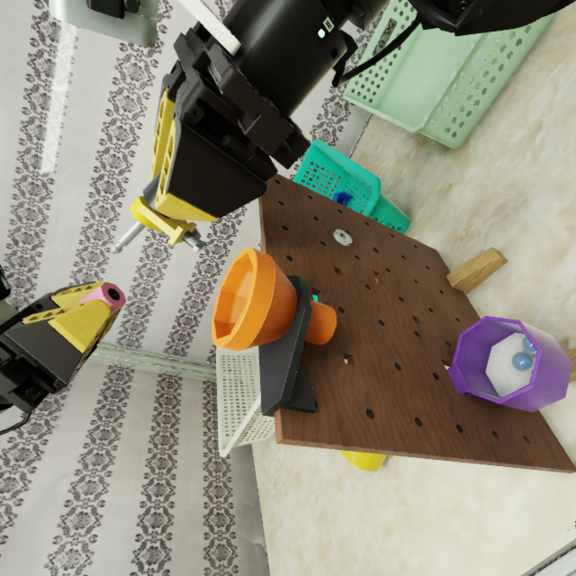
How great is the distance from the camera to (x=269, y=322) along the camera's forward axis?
0.159 metres

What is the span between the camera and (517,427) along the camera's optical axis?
268 mm

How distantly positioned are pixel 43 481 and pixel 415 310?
75.7cm

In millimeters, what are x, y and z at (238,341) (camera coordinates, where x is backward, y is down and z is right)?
(-159, 25, -24)

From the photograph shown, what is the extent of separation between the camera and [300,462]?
633 mm

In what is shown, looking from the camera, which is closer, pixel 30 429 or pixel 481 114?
pixel 481 114

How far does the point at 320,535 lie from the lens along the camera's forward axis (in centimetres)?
53.0

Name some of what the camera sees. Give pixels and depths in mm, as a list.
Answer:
- funnel (262,291): 154 mm
- white plastic basket (263,434): 728 mm
- bracket (275,385): 168 mm
- teal plastic basket (321,157): 743 mm

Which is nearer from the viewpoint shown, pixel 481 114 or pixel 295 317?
pixel 295 317

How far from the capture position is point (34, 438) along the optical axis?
69.8cm

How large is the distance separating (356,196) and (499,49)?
32.8cm

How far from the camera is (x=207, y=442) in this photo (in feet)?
2.848

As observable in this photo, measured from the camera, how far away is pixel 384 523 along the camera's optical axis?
1.412 ft

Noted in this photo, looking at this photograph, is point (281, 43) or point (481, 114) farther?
point (481, 114)

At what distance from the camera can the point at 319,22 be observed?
6.22 inches

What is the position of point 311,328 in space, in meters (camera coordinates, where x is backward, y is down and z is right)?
(-0.184, 0.022, 0.013)

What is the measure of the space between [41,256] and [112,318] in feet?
2.104

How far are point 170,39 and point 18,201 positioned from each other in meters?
0.462
